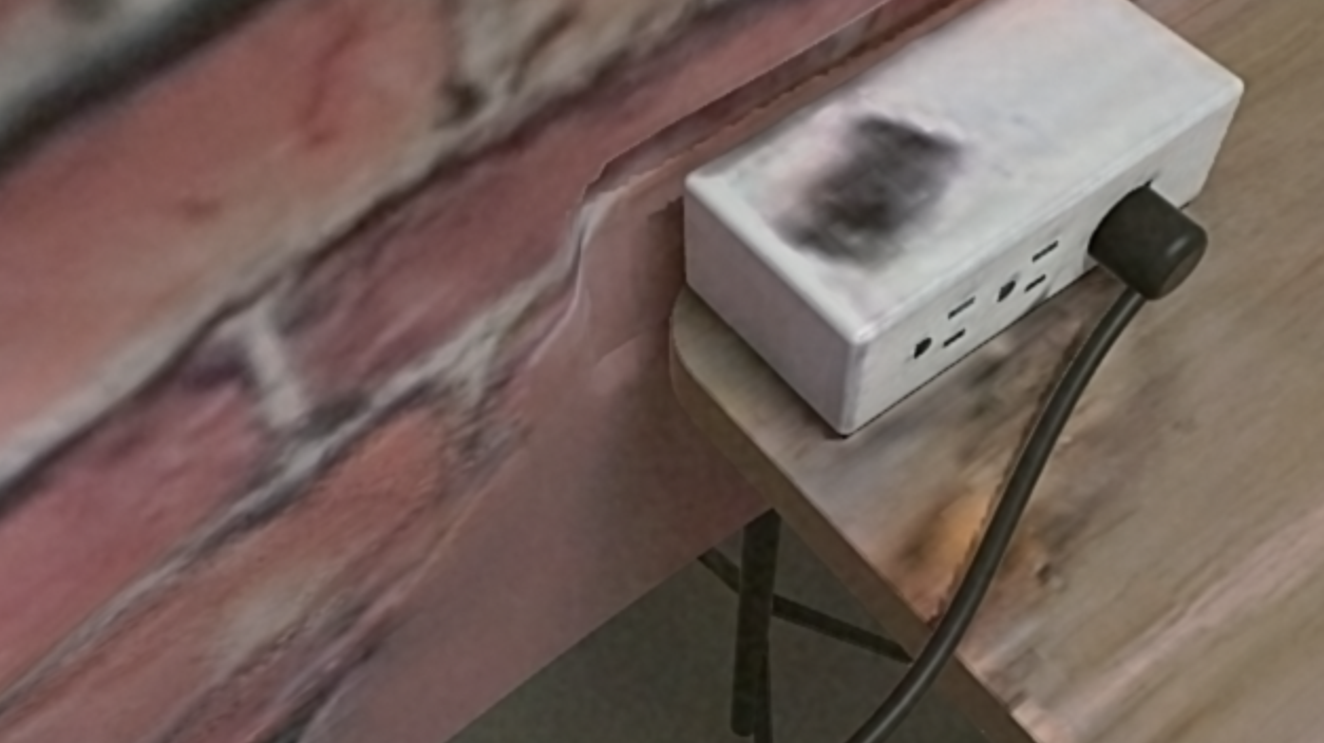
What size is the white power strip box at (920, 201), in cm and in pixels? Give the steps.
Real size ≈ 14.7 cm
Opposite edges: (734, 329), (1171, 29)
Apparent size = √((1171 - 734)² + (329 - 29)²) = 530 px
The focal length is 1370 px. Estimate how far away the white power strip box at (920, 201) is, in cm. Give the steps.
Distance = focal length · real size / apparent size = 1370 · 14.7 / 530 = 38.0 cm
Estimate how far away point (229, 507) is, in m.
0.330
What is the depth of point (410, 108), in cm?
26.9
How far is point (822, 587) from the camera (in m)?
1.322
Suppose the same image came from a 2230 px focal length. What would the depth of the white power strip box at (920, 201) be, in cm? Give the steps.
Distance = focal length · real size / apparent size = 2230 · 14.7 / 530 = 61.9 cm
